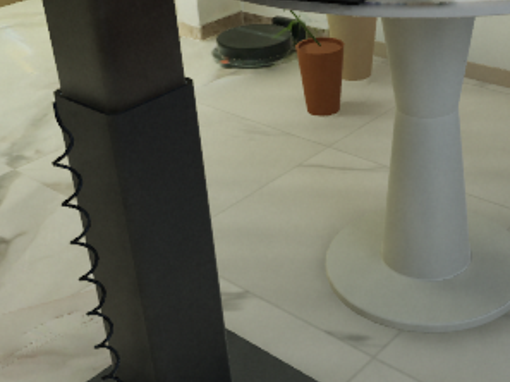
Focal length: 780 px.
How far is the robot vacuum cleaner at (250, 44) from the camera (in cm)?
328.6
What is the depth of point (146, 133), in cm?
114.2
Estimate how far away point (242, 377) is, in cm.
159.7
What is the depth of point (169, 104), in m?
1.161
